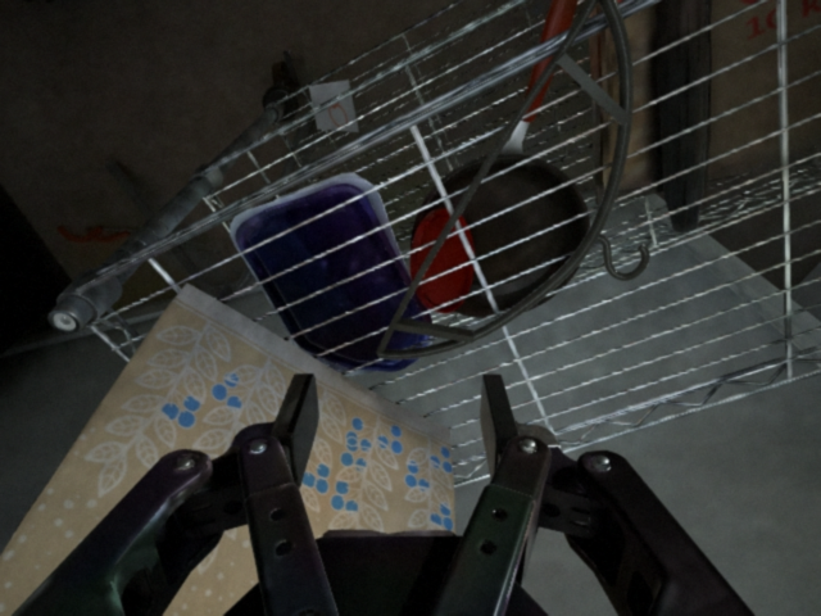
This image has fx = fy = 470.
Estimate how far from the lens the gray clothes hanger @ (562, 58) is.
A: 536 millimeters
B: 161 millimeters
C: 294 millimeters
C
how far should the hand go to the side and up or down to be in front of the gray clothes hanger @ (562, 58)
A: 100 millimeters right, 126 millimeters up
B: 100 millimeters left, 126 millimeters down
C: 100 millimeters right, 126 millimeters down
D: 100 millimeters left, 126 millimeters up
A
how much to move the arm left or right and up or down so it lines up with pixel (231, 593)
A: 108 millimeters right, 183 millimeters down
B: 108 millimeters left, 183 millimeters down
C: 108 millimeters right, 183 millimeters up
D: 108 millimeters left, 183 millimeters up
B
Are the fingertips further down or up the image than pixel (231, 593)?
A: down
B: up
B
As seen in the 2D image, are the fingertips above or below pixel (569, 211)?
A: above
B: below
B
